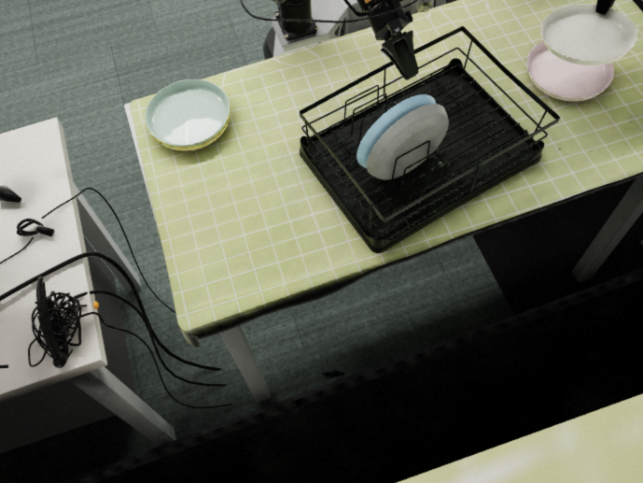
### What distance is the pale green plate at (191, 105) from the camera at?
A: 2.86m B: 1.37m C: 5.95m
B

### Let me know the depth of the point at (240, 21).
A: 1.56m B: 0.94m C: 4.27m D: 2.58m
D

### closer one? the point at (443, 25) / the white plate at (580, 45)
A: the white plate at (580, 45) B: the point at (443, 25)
A

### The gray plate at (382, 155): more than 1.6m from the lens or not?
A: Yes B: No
B

